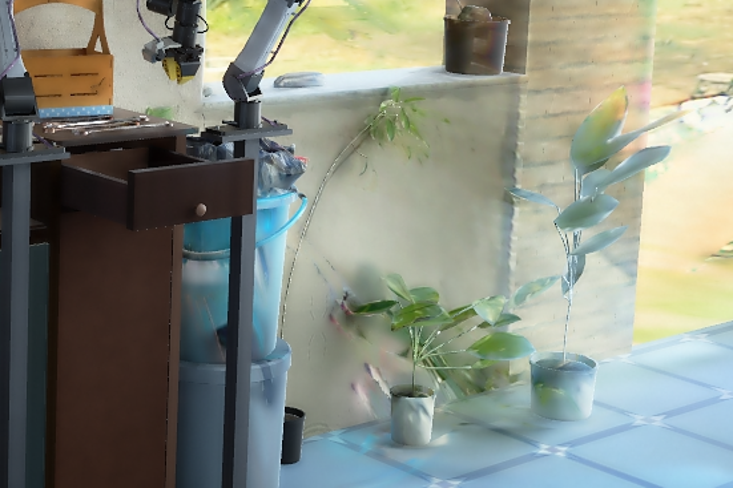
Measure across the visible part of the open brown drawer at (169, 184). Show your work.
Physical size ~ 42.5 cm
Edges: (61, 196), (254, 176)
Apparent size = sqrt((254 - 61)**2 + (196 - 176)**2) = 194 px
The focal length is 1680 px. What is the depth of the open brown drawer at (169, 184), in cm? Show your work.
Distance from the camera = focal length * physical size / apparent size = 1680 * 42.5 / 194 = 368.0 cm
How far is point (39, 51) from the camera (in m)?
4.040
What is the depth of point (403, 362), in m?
5.066
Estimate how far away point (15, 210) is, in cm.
345.5
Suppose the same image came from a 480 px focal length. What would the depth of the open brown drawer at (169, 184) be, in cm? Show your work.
Distance from the camera = focal length * physical size / apparent size = 480 * 42.5 / 194 = 105.2 cm
